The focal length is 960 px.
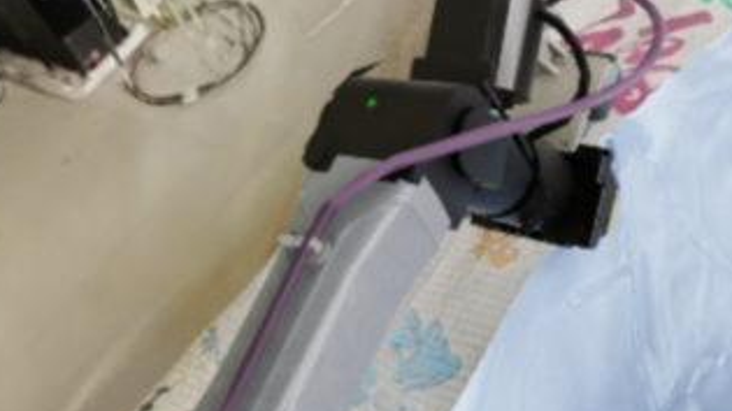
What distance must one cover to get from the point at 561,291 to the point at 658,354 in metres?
0.125

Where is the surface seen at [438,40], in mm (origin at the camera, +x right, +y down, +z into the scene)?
(40, -92, 530)

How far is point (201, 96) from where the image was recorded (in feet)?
7.206

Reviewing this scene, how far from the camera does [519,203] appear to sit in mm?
573

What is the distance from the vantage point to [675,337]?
78.8 centimetres

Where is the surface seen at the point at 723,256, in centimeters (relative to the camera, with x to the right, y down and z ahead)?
(31.4, 4.5, 83.3)

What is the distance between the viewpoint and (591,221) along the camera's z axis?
1.958 feet

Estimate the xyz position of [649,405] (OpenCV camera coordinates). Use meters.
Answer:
(0.227, 0.159, 0.769)

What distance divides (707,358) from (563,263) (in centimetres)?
18.6

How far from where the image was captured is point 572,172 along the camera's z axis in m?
0.609

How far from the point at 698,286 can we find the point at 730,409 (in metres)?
0.103

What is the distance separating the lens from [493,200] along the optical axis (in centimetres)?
54.6

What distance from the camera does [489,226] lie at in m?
0.641

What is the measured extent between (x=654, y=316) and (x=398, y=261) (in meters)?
0.408

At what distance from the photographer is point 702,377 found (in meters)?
0.787

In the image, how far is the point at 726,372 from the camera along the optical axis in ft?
2.609

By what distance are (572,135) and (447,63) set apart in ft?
0.399
